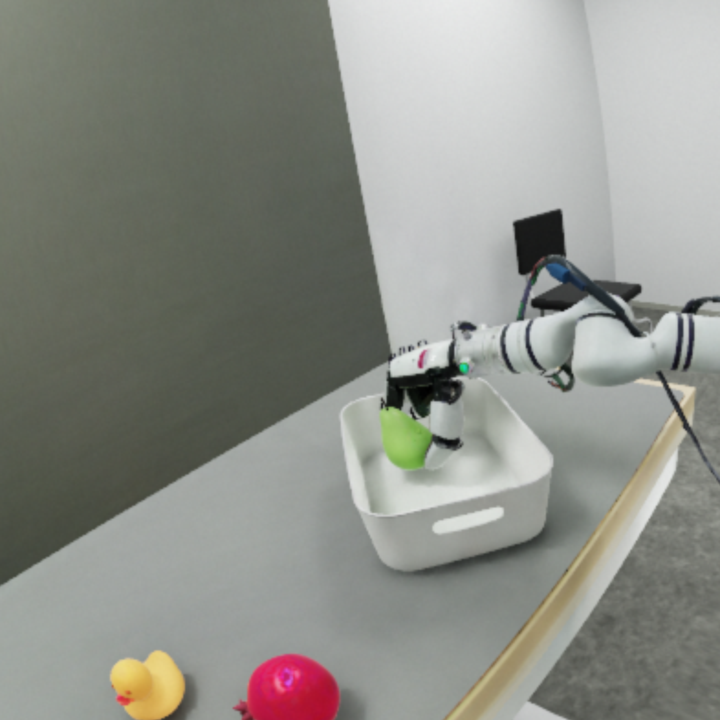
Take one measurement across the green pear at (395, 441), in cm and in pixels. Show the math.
Real size ≈ 5.9 cm
Opposite edges: (386, 456), (411, 417)
Apparent size = √((411 − 386)² + (456 − 417)²) = 46 px
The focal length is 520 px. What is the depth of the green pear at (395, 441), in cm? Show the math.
Depth = focal length × real size / apparent size = 520 × 5.9 / 46 = 66.7 cm
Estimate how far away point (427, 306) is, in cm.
226.0
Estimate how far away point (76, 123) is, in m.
1.038
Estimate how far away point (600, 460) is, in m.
0.671
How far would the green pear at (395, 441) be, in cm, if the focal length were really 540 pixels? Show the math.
Depth = focal length × real size / apparent size = 540 × 5.9 / 46 = 69.3 cm
